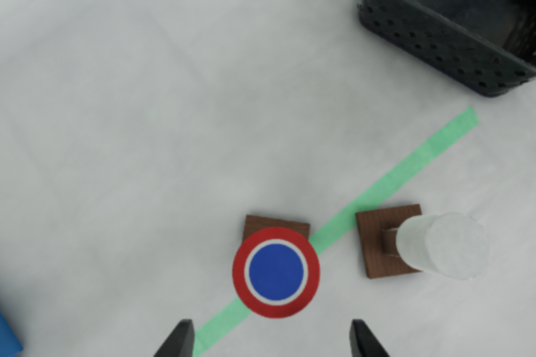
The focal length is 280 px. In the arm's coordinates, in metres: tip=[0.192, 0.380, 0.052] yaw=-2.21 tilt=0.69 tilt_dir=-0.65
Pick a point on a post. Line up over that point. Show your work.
Post: at (441, 252)
Spot straight below the gripper: (272, 317)
Gap right in the picture ~ 0.102 m
Gap up in the picture ~ 0.024 m
Picture right, in the arm's axes = (cos(yaw), sin(yaw)) = (cos(-2.21), sin(-2.21)) = (-0.597, -0.803)
Picture up, in the arm's axes = (-sin(yaw), cos(yaw)) = (0.803, -0.597)
Move = gap right * picture right + gap up * picture up = 0.102 * (-0.597, -0.803) + 0.024 * (0.803, -0.597) = (-0.042, -0.096) m
Goal = tip + move = (0.192, 0.380) + (-0.042, -0.096) = (0.150, 0.284) m
Distance to move = sqrt((-0.042)**2 + (-0.096)**2) = 0.105 m
Lined up before the move (within 0.02 m)? 0.105 >= 0.02, so no
